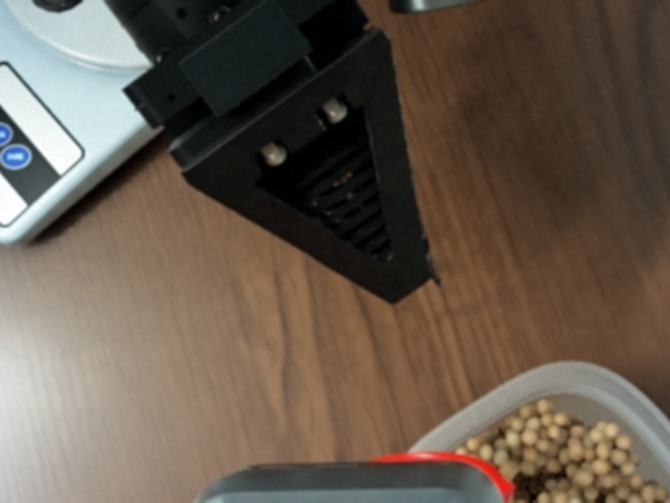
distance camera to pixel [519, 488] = 37.8 cm
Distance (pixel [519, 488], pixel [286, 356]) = 12.1 cm
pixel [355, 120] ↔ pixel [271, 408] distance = 19.0 cm
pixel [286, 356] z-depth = 42.4 cm
